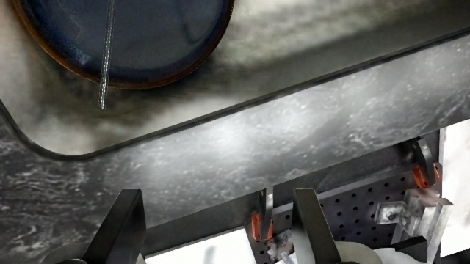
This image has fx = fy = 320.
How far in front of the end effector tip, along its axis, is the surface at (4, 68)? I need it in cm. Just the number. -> 15.7
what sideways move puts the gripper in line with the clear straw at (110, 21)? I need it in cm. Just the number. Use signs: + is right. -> -12.1
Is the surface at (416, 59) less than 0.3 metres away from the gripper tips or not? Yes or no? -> Yes.
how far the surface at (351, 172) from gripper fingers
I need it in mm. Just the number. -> 387
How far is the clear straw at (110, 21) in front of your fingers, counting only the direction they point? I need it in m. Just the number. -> 0.241
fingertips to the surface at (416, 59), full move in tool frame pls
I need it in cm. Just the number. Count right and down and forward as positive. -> 16.1, -2.8, 17.2
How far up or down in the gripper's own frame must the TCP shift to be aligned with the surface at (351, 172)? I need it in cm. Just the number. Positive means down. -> 15.9
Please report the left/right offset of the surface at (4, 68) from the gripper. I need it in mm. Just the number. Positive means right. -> -183
